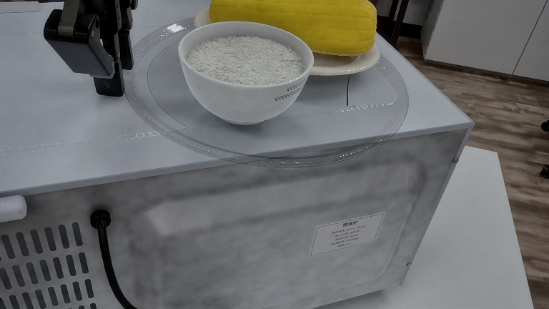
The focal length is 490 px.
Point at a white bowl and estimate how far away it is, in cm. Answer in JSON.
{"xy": [247, 101], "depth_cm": 33.5}
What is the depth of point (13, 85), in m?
0.399
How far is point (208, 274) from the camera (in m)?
0.412
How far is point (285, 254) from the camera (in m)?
0.433
